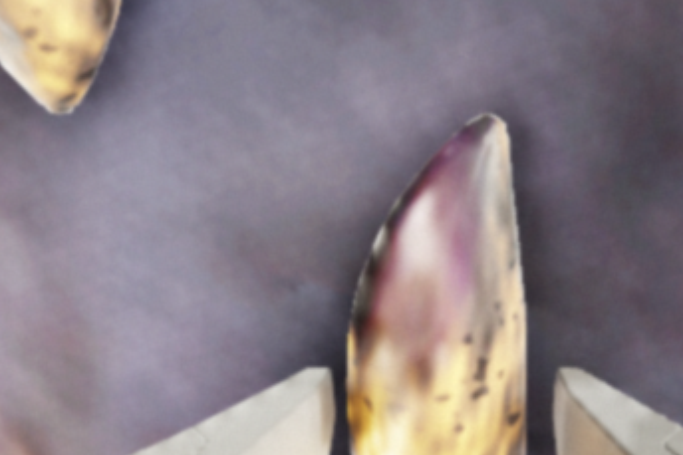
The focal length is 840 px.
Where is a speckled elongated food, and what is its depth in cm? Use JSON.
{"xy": [429, 306], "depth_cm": 12.4}
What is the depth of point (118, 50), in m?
0.128
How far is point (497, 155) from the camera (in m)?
0.124
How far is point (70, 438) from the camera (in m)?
0.164
